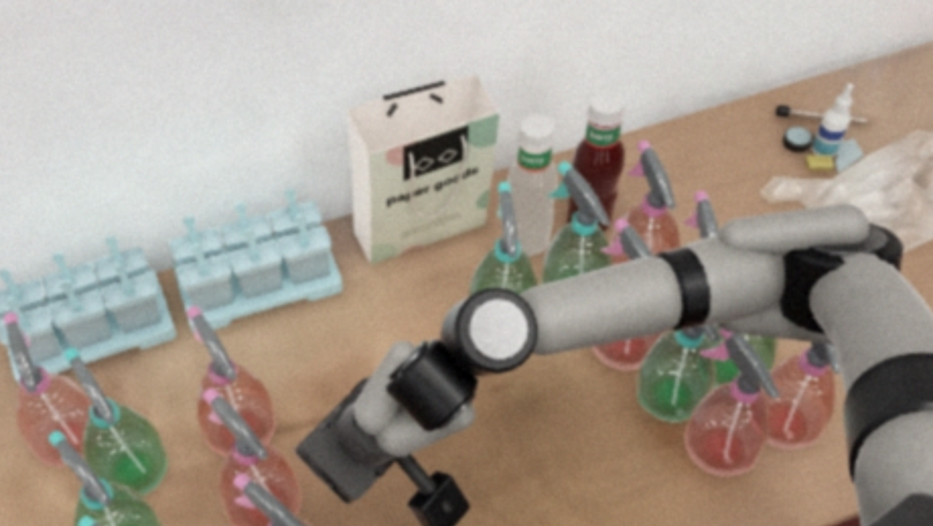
<question>Hey, how wide's the white paper gift bag @ (433, 126)?</question>
<answer>~0.6 ft</answer>
<question>The light blue kitchenware @ (116, 297) to the white paper gift bag @ (433, 126), how far?</question>
<answer>~1.4 ft</answer>
